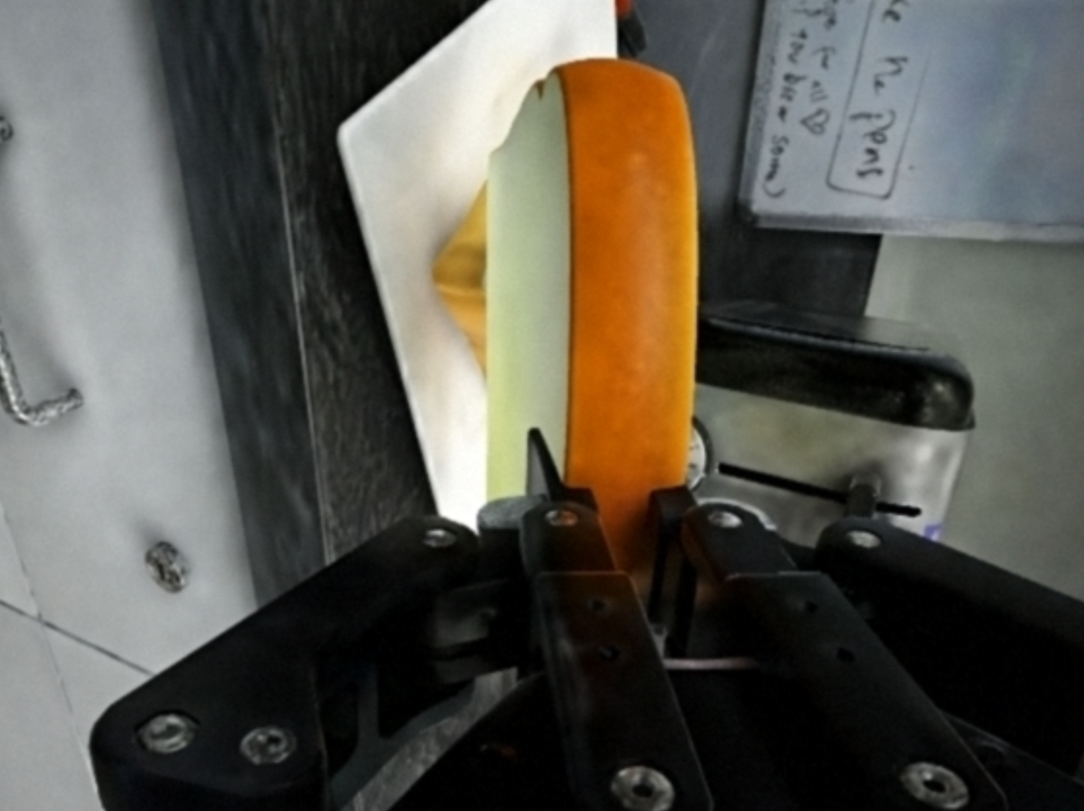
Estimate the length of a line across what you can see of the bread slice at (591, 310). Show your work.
Actual span ≈ 7.1 cm
Edge pixels: (591, 58), (591, 488)
Span in the image = 488 − 58 = 430 px
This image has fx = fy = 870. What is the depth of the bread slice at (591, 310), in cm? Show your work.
Distance = focal length × actual span ÷ span in the image = 870 × 7.1 ÷ 430 = 14.4 cm
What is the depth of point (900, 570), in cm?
11.7
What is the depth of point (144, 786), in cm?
8.1
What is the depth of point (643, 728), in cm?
8.1
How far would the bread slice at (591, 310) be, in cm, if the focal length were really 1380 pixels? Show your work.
Distance = focal length × actual span ÷ span in the image = 1380 × 7.1 ÷ 430 = 22.8 cm
